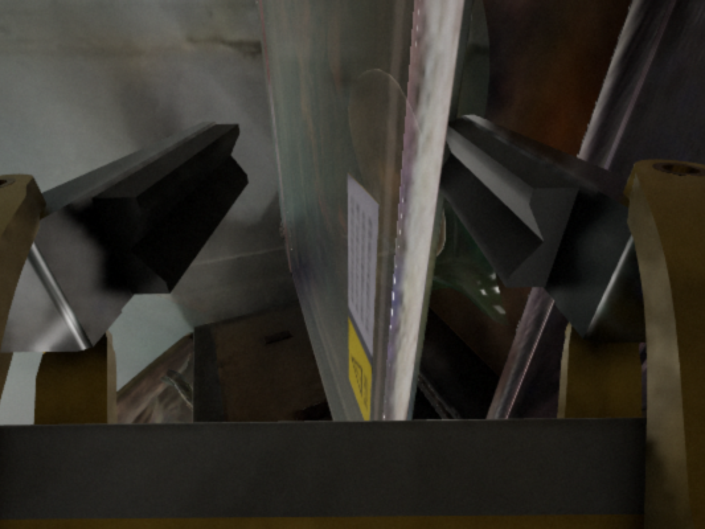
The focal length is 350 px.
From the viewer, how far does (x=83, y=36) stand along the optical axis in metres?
0.466

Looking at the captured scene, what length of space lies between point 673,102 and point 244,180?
0.502ft

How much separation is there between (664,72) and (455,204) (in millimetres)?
87

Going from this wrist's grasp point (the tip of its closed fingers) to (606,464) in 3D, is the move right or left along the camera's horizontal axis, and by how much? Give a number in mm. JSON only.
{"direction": "right", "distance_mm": 19}

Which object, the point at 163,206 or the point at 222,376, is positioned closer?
the point at 163,206

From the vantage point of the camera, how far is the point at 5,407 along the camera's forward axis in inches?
28.41

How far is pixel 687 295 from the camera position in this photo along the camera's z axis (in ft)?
0.079

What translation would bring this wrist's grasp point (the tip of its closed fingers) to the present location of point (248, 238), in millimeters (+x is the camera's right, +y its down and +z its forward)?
(-218, -12, 608)

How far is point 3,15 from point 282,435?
0.678 m

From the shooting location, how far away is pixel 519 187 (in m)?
0.063

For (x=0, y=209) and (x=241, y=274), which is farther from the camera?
(x=241, y=274)

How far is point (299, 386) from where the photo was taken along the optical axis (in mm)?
525

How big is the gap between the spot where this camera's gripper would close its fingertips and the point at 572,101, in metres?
0.161

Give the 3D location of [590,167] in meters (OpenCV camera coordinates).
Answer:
(0.043, -0.018, 0.065)

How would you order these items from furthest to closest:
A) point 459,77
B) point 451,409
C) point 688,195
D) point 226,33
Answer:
point 226,33
point 451,409
point 459,77
point 688,195

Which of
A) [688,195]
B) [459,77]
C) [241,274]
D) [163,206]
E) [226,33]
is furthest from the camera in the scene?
[241,274]

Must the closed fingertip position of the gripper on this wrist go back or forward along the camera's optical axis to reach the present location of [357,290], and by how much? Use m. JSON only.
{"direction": "forward", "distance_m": 0.048}

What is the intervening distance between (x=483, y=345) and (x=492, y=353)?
11 millimetres

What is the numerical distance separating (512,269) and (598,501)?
0.178 ft

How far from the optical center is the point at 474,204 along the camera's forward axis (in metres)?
0.090

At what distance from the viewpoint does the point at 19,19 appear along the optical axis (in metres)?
0.433

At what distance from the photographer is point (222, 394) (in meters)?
0.523

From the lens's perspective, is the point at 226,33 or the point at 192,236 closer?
the point at 192,236

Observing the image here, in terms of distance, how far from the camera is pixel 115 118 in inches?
20.85

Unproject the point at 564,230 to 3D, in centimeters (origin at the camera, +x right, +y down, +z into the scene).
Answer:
(3.7, -0.6, 6.3)

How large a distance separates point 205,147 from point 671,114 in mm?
159

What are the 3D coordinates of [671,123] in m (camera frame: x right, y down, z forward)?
(0.117, -0.052, 0.132)
